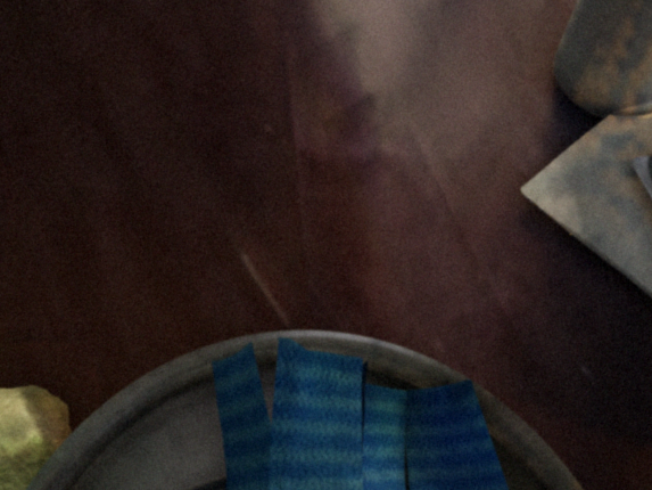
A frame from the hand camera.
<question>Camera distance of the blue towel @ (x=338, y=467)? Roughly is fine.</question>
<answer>17 cm</answer>
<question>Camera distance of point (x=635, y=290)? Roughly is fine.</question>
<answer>34 cm</answer>
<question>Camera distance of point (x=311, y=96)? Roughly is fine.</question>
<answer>38 cm</answer>
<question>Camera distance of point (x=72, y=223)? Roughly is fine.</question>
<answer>34 cm</answer>
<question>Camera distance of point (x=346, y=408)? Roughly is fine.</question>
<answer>17 cm</answer>
